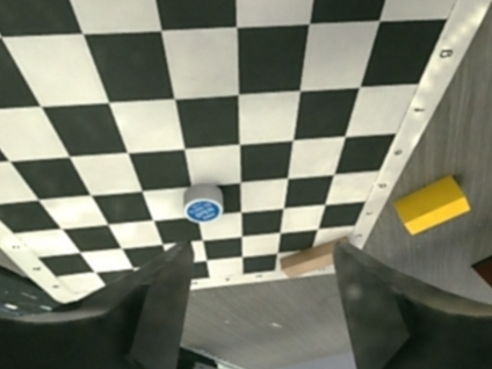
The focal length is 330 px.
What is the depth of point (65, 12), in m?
0.148
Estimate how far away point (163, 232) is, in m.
0.288
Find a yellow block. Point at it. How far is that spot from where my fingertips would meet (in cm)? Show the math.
Where the fingertips would meet: at (261, 238), depth ≈ 14.5 cm
Yellow block: at (448, 200), depth ≈ 26.7 cm
Ahead = object depth - fingertip depth = 26.7 - 14.5 = 12.2 cm
Right of the fingertips ≈ 15.7 cm
Down from the fingertips ≈ -2.3 cm
Distance = sqrt(ahead^2 + right^2 + down^2) = sqrt(12.2^2 + 15.7^2 + (-2.3)^2) = 20.0 cm
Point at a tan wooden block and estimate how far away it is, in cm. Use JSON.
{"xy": [320, 254], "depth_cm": 32.8}
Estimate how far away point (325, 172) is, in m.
0.252
